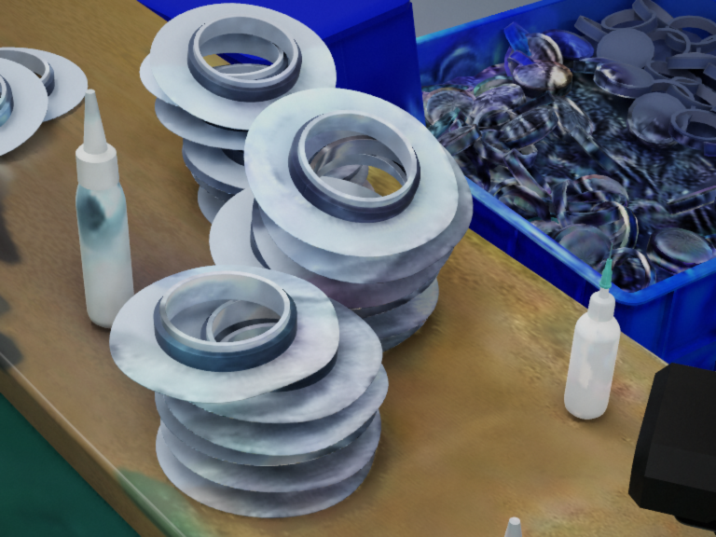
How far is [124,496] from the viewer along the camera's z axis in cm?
84.9

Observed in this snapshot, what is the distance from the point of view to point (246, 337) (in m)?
0.86

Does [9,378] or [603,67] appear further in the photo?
[603,67]

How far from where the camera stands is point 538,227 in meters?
1.75

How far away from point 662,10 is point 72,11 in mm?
1097

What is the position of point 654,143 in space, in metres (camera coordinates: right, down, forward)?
(0.332, -0.141, 1.928)

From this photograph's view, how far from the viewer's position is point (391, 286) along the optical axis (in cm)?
89.1

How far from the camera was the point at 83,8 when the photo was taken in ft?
4.15

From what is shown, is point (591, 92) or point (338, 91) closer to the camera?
point (338, 91)

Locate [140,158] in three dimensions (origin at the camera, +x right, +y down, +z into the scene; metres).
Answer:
(-0.139, -0.070, 1.096)

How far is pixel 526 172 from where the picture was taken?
1.78 m

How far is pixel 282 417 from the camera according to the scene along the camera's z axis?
801 mm

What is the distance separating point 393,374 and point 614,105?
1.14 meters

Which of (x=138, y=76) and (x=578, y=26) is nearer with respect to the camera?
(x=138, y=76)

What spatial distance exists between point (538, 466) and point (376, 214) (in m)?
0.15

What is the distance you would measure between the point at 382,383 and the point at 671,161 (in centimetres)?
112.1

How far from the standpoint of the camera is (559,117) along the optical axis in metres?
1.93
